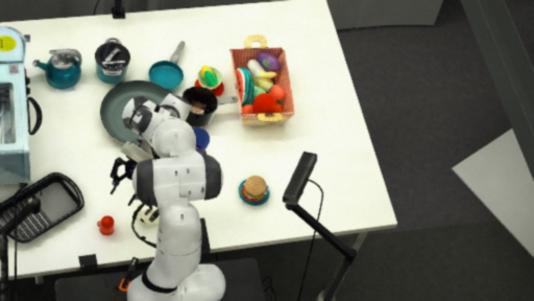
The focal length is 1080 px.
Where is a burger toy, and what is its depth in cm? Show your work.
Position in the image: (257, 193)
Edge pixels: (254, 175), (254, 201)
Span in the image = 201 - 175 = 26 px
Physical span: about 8.2 cm
Depth = focal length * physical span / span in the image = 1080 * 8.2 / 26 = 340.6 cm
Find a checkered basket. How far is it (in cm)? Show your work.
Position in the image: (249, 120)
Edge pixels: (254, 34), (269, 125)
Span in the image = sqrt((269 - 254)^2 + (125 - 34)^2) = 92 px
Physical span: about 31.0 cm
Depth = focal length * physical span / span in the image = 1080 * 31.0 / 92 = 363.9 cm
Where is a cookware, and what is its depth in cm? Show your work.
Position in the image: (116, 51)
Edge pixels: (95, 56), (130, 56)
Span in the image = 130 - 95 = 35 px
Physical span: about 11.1 cm
Depth = focal length * physical span / span in the image = 1080 * 11.1 / 35 = 342.5 cm
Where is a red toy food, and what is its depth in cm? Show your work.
Position in the image: (259, 102)
Edge pixels: (252, 103), (276, 102)
Span in the image = sqrt((276 - 252)^2 + (103 - 102)^2) = 24 px
Physical span: about 7.5 cm
Depth = focal length * physical span / span in the image = 1080 * 7.5 / 24 = 337.5 cm
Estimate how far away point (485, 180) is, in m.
4.489
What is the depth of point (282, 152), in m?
3.473
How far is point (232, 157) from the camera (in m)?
3.432
